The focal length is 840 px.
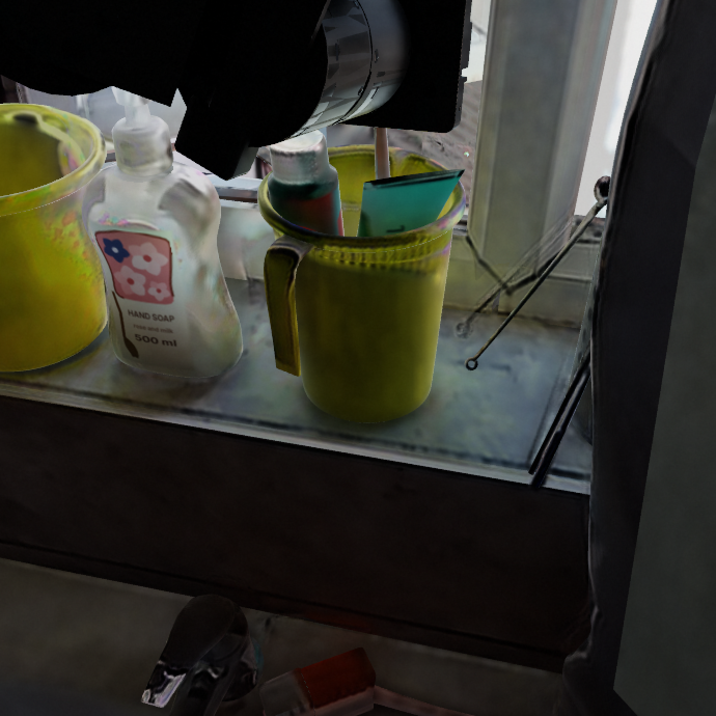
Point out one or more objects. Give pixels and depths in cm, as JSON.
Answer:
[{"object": "brush", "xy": [304, 705], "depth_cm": 52.2}, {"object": "chrome tap", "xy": [225, 649], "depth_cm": 52.4}, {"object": "white soap bottle", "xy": [185, 307], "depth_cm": 50.2}]

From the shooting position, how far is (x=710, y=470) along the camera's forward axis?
0.027m

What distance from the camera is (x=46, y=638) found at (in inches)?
23.54

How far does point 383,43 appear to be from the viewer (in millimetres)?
330

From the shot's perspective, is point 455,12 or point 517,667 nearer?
point 455,12

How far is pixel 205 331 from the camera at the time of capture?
0.516 meters

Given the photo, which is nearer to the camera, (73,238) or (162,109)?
(73,238)

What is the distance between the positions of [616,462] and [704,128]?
142 millimetres

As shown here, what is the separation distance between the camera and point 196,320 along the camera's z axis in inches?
20.04

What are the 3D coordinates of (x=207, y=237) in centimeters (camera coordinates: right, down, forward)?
(-8.6, -6.8, 48.4)

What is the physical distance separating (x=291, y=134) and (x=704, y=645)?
0.278 meters

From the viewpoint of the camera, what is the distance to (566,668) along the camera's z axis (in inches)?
19.22

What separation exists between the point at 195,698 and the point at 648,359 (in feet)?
1.143

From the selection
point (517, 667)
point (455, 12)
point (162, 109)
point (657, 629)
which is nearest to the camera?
point (657, 629)

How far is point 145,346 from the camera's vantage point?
52.3cm

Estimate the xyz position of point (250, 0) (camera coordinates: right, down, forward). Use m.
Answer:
(-0.033, -0.109, 0.267)

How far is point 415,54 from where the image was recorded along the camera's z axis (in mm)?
368

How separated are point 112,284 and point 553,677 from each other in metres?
0.396
